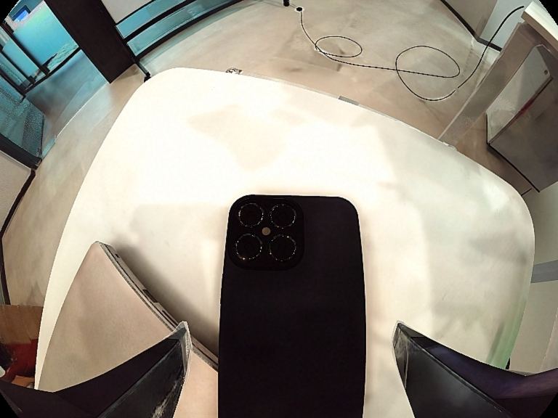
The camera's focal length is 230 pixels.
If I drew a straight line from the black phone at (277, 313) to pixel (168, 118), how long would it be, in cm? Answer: about 19.4 centimeters
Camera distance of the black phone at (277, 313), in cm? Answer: about 11.2 centimeters
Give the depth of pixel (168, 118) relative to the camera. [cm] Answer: about 19.2 centimeters
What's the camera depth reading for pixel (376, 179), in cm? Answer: about 15.4 centimeters
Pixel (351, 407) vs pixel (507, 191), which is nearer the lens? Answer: pixel (351, 407)
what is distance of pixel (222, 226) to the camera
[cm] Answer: about 15.5 centimeters
